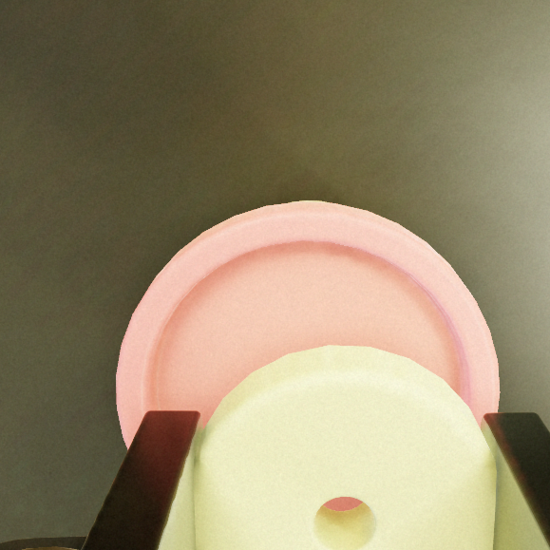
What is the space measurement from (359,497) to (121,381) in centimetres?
4.2

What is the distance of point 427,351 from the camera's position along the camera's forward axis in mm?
128

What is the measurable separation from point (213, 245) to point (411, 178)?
0.224 ft

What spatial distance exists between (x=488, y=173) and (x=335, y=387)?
3.69 inches

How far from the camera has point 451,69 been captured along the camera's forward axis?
174mm

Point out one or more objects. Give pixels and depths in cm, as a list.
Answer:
- small yellow disc [282,419]: 9.8 cm

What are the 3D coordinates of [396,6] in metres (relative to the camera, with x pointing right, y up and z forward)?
(0.023, 0.049, 0.172)

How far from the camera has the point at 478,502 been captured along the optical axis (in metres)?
0.099

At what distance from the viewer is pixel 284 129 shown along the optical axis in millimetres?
177

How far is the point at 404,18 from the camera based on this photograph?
172 mm

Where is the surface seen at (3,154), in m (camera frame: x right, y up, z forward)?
(-0.052, 0.023, 0.180)

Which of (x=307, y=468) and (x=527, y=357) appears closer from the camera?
(x=307, y=468)

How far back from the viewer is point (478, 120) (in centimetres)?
17.6

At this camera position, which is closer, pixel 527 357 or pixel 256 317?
pixel 256 317

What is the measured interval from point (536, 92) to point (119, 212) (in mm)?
84

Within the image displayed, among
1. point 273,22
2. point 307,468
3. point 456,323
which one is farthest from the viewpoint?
point 273,22

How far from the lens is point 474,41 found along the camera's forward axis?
6.79 inches

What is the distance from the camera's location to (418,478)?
3.89 inches
